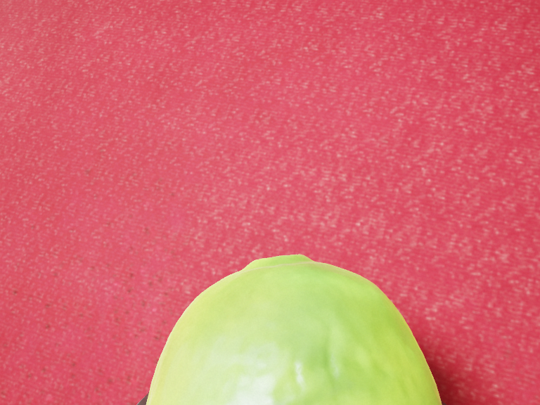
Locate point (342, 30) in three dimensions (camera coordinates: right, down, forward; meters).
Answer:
(0.029, -0.070, 0.190)

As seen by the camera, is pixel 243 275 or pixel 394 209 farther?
pixel 394 209

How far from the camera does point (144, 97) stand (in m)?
0.198

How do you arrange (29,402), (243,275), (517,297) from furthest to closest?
(29,402) → (517,297) → (243,275)

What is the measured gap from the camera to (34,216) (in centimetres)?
19.1

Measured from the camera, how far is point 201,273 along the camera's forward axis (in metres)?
0.171

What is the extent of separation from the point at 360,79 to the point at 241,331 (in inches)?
5.16

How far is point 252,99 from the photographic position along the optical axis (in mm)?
188

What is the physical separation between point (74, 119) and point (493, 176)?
17.0 centimetres

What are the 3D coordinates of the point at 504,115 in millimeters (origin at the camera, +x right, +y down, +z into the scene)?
(84, -31, 166)

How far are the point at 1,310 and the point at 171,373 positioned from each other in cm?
13.5

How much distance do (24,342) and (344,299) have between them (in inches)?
5.77

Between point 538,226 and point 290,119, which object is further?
point 290,119

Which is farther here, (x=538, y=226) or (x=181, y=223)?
(x=181, y=223)

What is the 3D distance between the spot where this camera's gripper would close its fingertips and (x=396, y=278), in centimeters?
6.4

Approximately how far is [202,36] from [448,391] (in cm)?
16.6

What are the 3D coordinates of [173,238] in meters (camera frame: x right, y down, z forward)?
(-0.037, 0.014, 0.177)

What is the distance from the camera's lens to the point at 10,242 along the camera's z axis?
190 mm

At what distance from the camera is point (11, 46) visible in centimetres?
22.2

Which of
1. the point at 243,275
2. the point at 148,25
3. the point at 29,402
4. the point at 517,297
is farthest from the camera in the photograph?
the point at 148,25

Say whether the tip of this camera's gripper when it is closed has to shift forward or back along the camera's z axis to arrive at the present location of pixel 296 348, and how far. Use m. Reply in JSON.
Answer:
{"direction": "back", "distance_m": 0.039}

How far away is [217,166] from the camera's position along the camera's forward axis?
18.2 cm

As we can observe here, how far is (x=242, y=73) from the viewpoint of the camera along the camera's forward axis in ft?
0.632

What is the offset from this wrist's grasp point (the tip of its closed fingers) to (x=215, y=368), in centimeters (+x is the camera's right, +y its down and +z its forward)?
(-1.3, -2.6, -3.7)

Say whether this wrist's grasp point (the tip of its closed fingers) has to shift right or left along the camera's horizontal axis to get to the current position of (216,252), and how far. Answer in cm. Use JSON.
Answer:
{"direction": "left", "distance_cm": 2.4}

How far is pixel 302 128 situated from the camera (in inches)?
7.09

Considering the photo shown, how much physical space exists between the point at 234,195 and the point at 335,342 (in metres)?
0.108
